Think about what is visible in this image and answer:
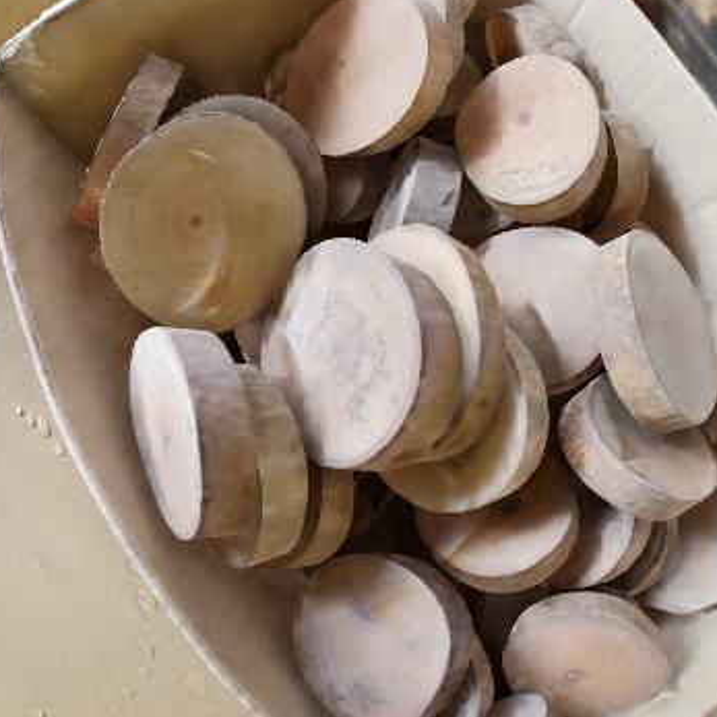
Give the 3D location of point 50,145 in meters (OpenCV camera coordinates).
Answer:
(-0.162, -0.096, 0.220)

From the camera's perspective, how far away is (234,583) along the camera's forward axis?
0.637ft

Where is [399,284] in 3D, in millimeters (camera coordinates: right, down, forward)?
(11, -20, 141)

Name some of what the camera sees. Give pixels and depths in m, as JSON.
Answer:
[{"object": "orange wooden disc", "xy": [606, 676], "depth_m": 0.167}]

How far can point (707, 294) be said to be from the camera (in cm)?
21.6

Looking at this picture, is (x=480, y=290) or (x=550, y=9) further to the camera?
(x=550, y=9)

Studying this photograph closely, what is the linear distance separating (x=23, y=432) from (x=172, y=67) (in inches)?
7.26

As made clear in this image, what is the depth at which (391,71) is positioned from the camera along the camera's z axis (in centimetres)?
18.4

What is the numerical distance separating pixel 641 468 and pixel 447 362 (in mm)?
80

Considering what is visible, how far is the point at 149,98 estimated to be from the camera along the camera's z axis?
0.606ft

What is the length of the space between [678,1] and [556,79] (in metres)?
0.271

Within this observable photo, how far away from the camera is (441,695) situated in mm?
158

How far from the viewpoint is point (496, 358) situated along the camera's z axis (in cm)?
15.0

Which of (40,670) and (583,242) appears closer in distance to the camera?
(583,242)

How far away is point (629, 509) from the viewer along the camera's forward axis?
16.1 centimetres

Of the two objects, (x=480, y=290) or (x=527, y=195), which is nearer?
(x=480, y=290)

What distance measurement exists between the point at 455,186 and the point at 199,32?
6.03 inches

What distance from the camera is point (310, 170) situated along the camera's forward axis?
0.591ft
